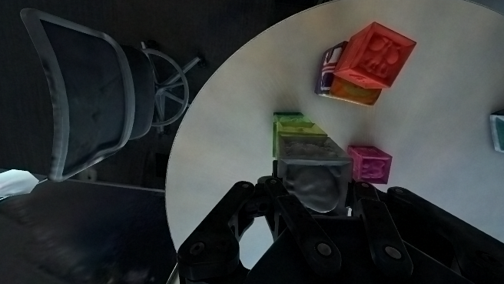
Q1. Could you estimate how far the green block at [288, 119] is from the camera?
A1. 26.7 centimeters

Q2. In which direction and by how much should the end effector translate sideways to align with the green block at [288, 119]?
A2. Left 0.6 centimeters

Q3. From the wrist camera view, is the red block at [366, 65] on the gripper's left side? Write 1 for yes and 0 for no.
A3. 0

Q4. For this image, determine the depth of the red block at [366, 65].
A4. 19.8 centimeters

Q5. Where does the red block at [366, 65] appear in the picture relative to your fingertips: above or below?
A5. Above

